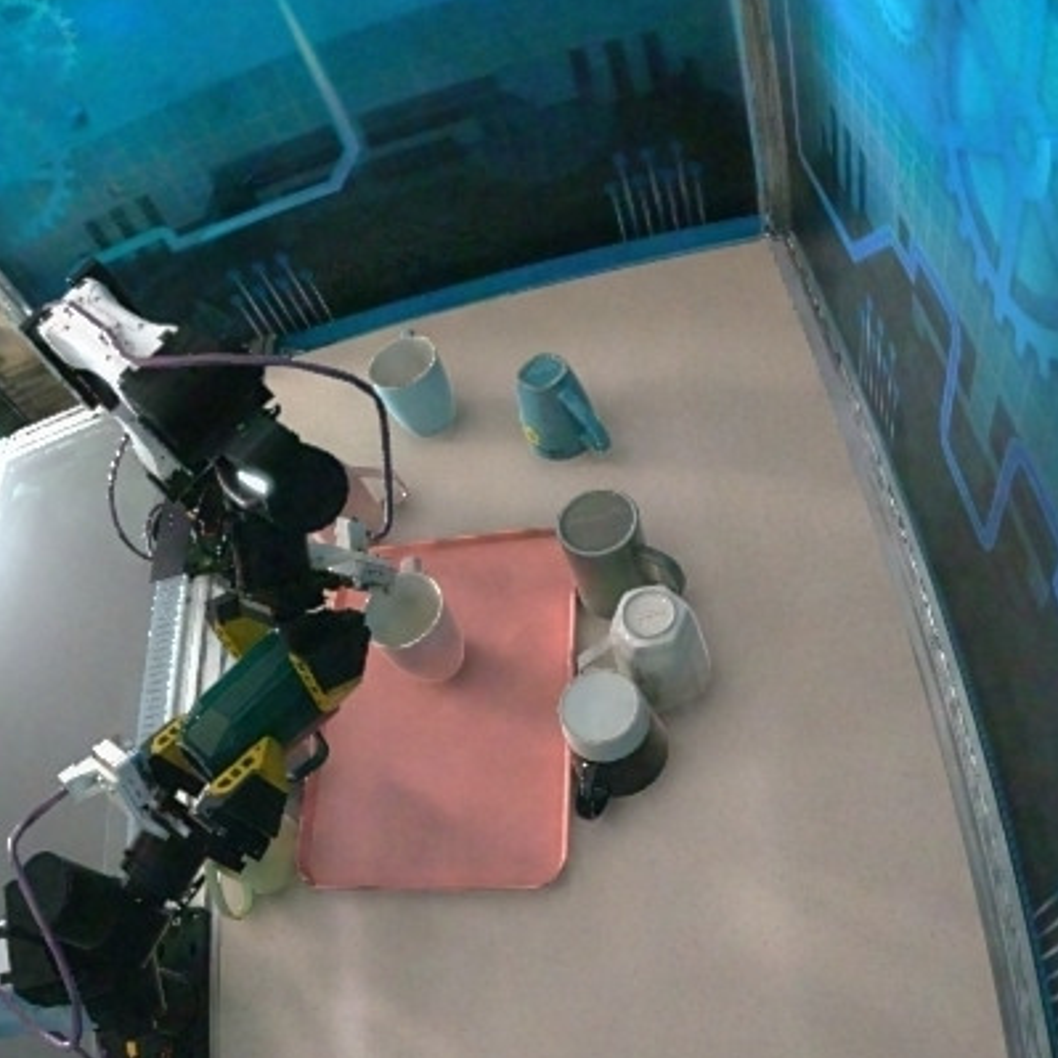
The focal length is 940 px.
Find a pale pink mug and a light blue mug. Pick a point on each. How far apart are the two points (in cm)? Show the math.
Pale pink mug: at (417, 616), depth ≈ 92.6 cm
Light blue mug: at (414, 361), depth ≈ 106.2 cm
Difference in the image plane ≈ 31.1 cm
Depth difference = 106.2 − 92.6 = 13.6 cm
Total distance = √(difference in the image plane² + depth difference²) = √(31.1² + 13.6²) = 33.9 cm
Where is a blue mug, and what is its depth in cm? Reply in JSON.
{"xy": [547, 422], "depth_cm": 97.2}
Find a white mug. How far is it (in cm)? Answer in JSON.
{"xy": [680, 658], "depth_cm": 78.9}
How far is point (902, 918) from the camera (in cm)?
72.5
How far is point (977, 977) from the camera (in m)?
0.69
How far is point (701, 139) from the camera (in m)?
1.04
